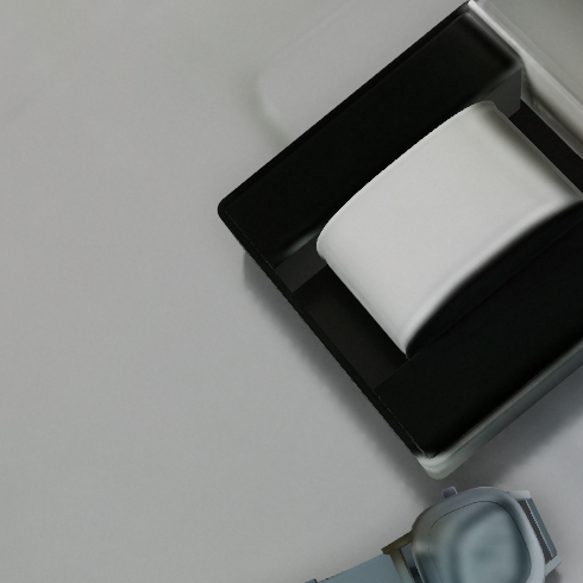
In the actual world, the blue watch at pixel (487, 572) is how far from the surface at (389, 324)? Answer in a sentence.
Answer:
The real-world distance between the blue watch at pixel (487, 572) and the surface at (389, 324) is approximately 7.3 cm.
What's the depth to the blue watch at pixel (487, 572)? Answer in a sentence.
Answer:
Looking through the camera, the blue watch at pixel (487, 572) is about 28.8 cm away.
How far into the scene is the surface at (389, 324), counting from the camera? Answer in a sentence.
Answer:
The range from the camera to the surface at (389, 324) is 30.0 cm.
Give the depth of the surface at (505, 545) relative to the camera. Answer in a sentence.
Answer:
The distance between the camera and the surface at (505, 545) comes out to 29.0 cm.
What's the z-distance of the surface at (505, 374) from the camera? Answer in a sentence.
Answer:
The surface at (505, 374) appears at a camera distance of 28.8 cm.
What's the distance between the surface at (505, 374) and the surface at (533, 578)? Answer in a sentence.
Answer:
As the crow flies, the surface at (505, 374) to the surface at (533, 578) is 5.6 cm.
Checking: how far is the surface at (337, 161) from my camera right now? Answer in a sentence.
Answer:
Looking through the camera, the surface at (337, 161) is about 31.4 cm away.
